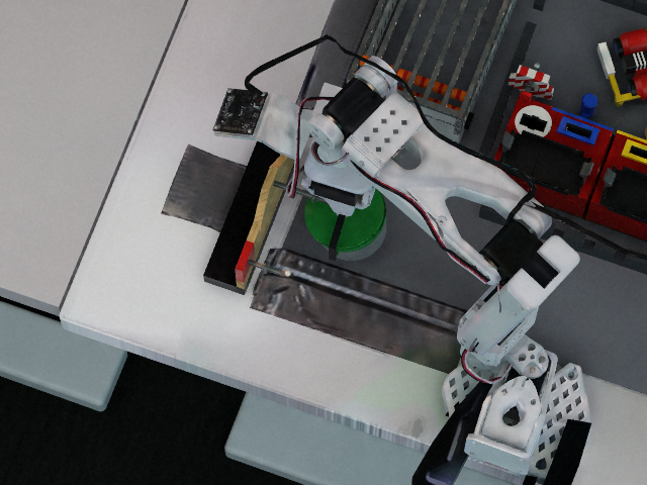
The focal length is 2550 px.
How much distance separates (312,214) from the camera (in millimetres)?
1834

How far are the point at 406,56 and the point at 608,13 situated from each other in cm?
15.8

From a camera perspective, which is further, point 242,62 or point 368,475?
point 368,475

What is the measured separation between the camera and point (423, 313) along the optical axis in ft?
6.106

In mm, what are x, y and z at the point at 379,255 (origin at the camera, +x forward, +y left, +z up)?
(1879, -41, -9)

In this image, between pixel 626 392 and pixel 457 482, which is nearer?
pixel 626 392

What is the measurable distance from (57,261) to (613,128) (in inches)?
16.55

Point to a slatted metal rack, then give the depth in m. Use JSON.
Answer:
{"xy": [451, 120], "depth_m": 1.865}

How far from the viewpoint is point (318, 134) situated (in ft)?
5.348

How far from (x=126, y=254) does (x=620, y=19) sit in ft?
1.370

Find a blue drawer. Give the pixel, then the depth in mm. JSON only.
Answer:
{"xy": [586, 100], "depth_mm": 1890}

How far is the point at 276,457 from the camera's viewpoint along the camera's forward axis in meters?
2.550

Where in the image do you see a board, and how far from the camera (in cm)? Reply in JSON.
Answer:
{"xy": [261, 201], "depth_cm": 182.0}

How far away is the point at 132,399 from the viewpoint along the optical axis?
2.601 meters

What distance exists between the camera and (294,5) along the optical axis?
1949mm

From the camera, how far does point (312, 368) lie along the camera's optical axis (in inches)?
72.84

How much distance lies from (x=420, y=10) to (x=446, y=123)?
87mm

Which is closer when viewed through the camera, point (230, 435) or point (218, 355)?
point (218, 355)

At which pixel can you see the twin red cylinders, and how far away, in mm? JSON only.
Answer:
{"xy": [628, 49], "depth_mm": 1914}

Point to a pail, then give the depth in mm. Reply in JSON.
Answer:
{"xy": [377, 239], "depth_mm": 1834}

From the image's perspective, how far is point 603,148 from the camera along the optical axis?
186.2 centimetres

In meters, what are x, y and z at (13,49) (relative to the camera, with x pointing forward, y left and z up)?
(1.935, 0.235, 0.147)
